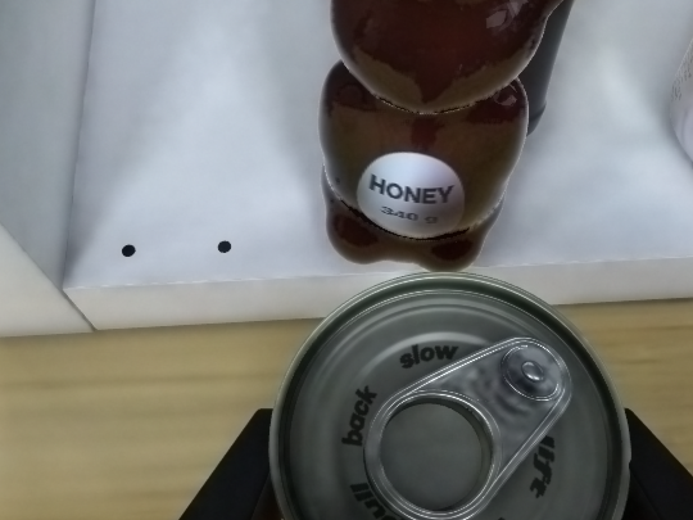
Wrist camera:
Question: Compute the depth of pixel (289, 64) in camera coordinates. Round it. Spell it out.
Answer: twelve inches

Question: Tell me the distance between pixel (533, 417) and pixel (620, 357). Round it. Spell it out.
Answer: seven inches

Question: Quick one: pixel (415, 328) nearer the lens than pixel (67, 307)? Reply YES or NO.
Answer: YES

